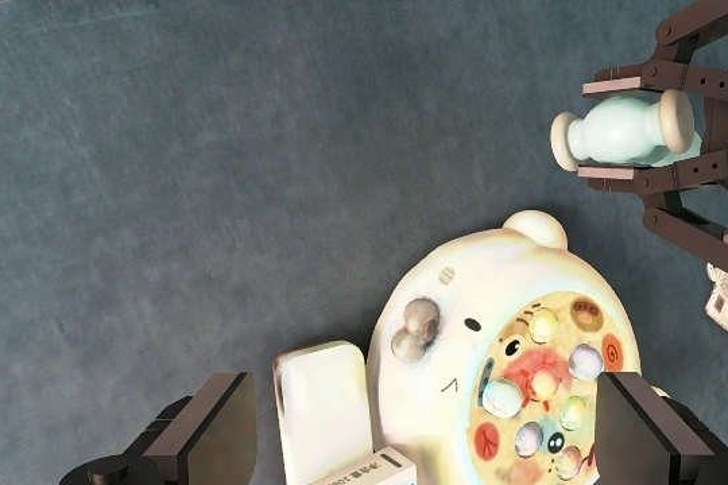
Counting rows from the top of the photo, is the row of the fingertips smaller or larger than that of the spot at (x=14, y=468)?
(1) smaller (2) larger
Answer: (1) smaller
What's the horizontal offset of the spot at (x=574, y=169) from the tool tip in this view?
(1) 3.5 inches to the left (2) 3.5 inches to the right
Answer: (2) 3.5 inches to the right
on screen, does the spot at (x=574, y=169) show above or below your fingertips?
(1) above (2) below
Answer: (1) above
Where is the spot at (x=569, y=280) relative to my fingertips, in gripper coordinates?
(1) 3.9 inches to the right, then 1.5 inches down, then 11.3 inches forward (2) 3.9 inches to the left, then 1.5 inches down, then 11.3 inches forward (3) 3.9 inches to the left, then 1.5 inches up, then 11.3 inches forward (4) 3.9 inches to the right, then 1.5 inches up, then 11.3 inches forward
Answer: (1) 3.9 inches to the right, then 1.5 inches down, then 11.3 inches forward
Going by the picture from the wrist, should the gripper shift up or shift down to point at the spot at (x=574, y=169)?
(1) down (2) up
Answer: (2) up
